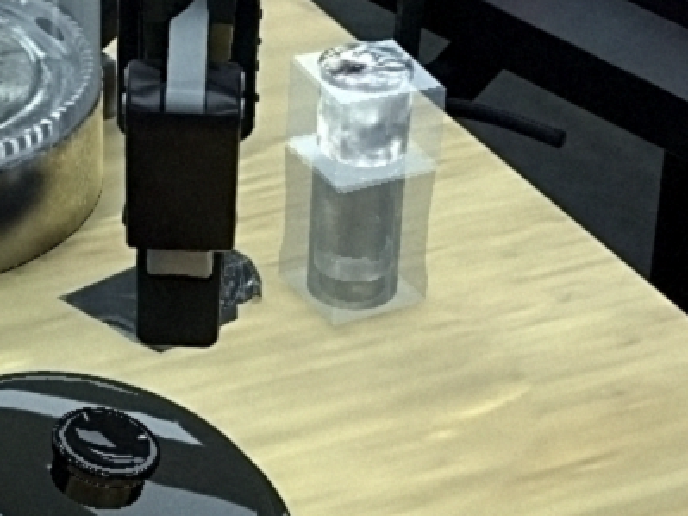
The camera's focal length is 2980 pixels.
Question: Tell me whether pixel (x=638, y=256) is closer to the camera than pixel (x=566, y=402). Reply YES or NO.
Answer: NO.

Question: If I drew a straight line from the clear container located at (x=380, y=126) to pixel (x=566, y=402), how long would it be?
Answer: 4.0 in.

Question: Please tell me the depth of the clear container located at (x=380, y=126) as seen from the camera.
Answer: 35.9 in.

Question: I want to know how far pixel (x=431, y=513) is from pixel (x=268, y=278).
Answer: 5.4 in.

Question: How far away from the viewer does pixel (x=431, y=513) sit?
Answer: 33.7 in.

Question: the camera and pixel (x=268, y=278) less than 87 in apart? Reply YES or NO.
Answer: YES.

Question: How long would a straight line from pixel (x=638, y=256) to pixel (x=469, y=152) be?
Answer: 60.7 in.

